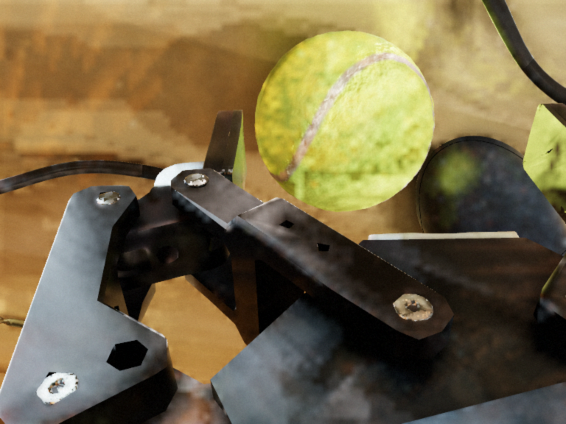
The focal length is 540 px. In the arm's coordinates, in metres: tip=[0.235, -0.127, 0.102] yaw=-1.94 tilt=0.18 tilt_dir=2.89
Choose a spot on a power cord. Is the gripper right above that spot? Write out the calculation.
Power cord: at (498, 18)
Going straight down, the gripper lands at: (357, 51)
Gap right in the picture: about 0.045 m
Gap up in the picture: about 0.015 m
Picture right, in the arm's axes = (cos(yaw), sin(yaw)) = (cos(-1.94), sin(-1.94)) = (-0.361, -0.933)
Picture up, in the arm's axes = (-sin(yaw), cos(yaw)) = (0.933, -0.361)
Move = gap right * picture right + gap up * picture up = 0.045 * (-0.361, -0.933) + 0.015 * (0.933, -0.361) = (-0.002, -0.047) m
Target = tip + move = (0.235, -0.127) + (-0.002, -0.047) = (0.233, -0.174) m
Length of the move = sqrt((-0.002)^2 + (-0.047)^2) = 0.047 m
Lined up (within 0.02 m)? 0.047 >= 0.02, so no
